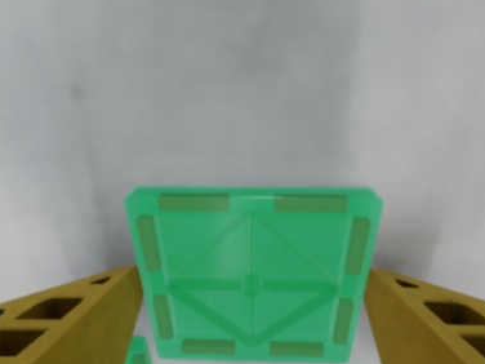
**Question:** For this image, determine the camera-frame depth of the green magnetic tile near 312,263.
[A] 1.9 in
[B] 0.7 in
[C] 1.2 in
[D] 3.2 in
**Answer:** D

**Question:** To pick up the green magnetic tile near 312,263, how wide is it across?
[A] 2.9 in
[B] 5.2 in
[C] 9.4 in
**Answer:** A

